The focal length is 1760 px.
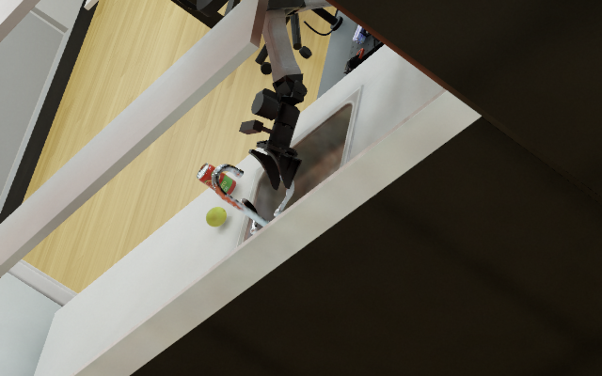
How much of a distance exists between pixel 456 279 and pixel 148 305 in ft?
3.54

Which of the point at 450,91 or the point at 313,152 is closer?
the point at 450,91

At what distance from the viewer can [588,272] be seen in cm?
427.9

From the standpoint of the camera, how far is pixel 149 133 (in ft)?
13.72

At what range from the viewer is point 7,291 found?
5.70 metres

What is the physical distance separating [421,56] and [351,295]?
33.14 inches

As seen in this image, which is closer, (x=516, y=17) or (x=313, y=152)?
(x=516, y=17)

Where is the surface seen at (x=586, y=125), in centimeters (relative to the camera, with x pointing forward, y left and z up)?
(393.9, -64.0, 14.0)

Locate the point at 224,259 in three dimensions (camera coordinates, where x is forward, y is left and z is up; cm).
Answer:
(447.3, 19.5, -18.3)

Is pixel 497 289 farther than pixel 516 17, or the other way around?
pixel 497 289

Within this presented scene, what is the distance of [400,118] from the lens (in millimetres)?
4330

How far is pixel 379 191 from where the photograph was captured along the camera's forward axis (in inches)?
165.28

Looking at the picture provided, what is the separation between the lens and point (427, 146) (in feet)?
13.34

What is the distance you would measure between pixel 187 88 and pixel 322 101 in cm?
79.3

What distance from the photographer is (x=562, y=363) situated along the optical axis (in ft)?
14.89

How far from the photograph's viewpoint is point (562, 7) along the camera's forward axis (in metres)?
3.71

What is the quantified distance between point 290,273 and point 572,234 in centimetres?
73.3
